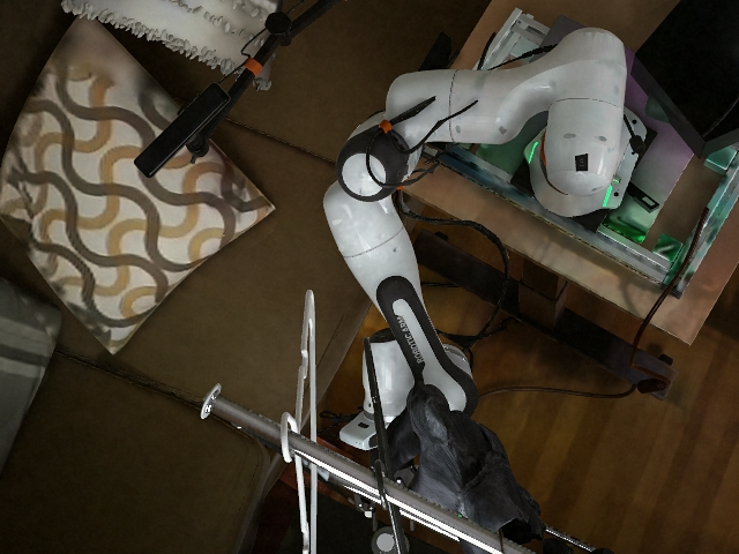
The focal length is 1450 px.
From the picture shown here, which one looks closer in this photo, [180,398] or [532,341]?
[180,398]

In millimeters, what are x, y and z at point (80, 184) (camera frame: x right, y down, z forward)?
(-540, -173, 2705)

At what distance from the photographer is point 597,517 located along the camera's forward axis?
3111mm

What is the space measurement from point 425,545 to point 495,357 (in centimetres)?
63.9

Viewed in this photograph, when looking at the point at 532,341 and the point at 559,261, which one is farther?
the point at 532,341

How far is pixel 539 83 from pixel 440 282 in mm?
1169

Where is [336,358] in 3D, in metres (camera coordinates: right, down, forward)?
(-0.064, 0.159, 2.831)

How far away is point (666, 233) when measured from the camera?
2.493 meters

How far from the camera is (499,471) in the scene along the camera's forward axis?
1648mm

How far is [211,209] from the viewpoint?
2.775m

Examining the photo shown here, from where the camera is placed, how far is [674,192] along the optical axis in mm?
2508

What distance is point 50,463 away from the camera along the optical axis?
277.4 centimetres

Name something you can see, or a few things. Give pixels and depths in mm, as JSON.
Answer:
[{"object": "hanger", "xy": [307, 313], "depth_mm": 1751}, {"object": "clothes rack", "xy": [365, 480], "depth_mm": 1526}]

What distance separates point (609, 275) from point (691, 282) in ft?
0.455

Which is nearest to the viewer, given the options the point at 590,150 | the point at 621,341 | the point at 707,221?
the point at 590,150

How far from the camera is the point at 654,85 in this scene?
2429 mm

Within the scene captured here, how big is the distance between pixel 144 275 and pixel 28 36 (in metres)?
0.508

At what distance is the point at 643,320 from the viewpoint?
2.468m
